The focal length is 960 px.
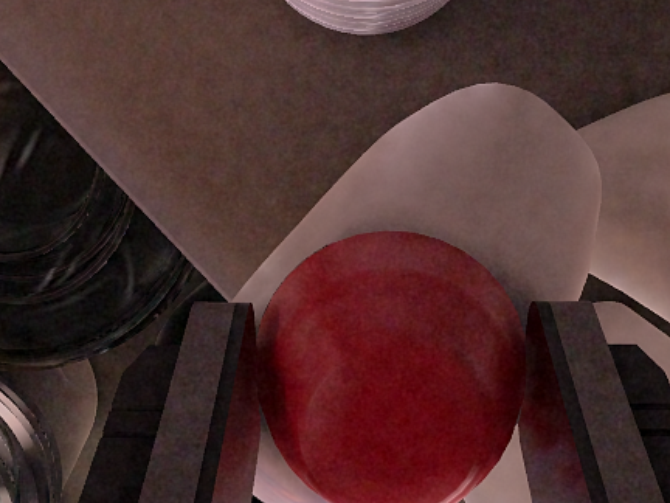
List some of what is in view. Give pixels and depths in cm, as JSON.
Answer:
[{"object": "white bottle", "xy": [514, 176], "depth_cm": 13.4}]

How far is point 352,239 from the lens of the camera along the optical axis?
11.9 cm

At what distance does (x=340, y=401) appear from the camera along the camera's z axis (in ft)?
0.313

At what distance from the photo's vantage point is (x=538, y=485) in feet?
0.363

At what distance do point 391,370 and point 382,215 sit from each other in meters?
0.031

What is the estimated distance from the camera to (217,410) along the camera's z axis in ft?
0.319

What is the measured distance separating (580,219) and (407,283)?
0.046 metres

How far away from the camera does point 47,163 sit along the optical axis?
1.054 m

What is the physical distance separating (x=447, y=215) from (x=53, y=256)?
88.2 centimetres

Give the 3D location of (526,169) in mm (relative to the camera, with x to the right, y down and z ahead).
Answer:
(27, -12, 138)

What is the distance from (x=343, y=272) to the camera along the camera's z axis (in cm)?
11.0

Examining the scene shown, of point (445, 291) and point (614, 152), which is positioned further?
point (614, 152)

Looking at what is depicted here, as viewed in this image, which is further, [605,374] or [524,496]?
[524,496]

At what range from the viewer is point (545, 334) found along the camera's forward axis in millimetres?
107

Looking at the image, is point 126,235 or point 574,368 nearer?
point 574,368

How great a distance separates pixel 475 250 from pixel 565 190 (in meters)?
0.028

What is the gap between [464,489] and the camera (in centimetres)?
9.7

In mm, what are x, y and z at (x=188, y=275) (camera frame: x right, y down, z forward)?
(-149, 25, 987)
